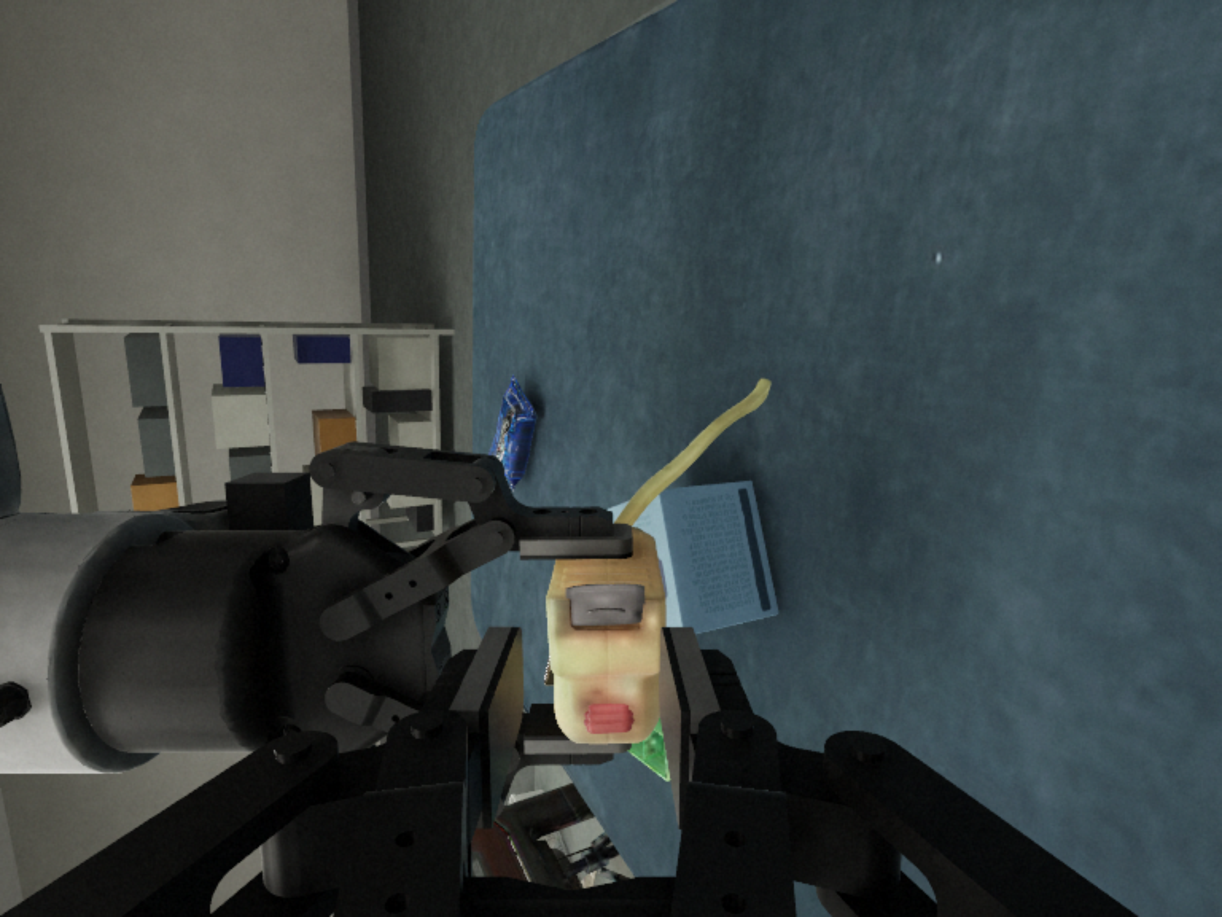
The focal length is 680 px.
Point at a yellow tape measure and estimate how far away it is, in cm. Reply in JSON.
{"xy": [624, 626], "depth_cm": 19.5}
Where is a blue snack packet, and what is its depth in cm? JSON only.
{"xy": [506, 438], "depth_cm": 75.5}
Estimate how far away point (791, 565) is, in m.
0.41
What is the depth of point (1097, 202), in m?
0.25
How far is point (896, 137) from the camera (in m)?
0.32
